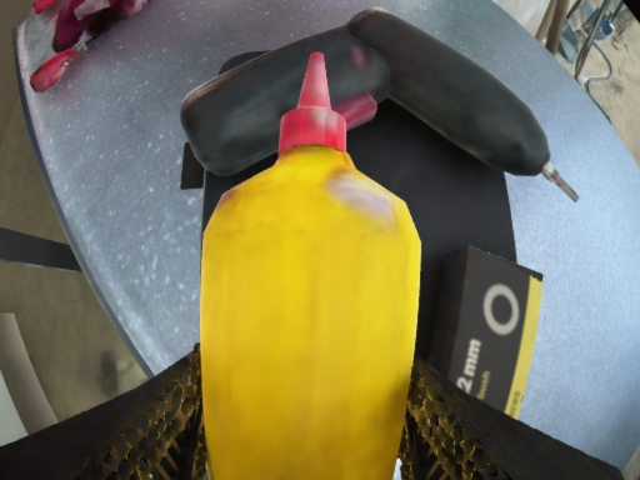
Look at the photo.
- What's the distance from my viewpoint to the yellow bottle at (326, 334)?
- 6.7 cm
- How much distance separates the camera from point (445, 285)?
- 14.2 cm
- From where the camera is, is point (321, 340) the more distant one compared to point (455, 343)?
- no
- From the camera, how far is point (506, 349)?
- 11.8 cm
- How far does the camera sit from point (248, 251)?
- 7.1 cm
